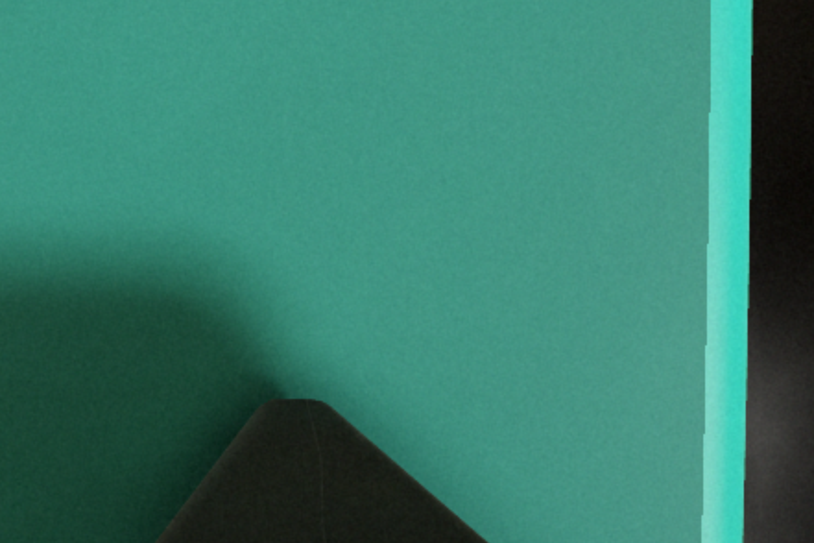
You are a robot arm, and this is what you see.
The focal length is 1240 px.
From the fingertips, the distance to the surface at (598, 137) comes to 3 centimetres.
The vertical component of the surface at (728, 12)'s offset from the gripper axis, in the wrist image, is 3 centimetres up.
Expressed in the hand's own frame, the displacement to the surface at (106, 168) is 1 centimetre left, 2 centimetres up and 1 centimetre forward.
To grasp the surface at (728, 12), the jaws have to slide right.
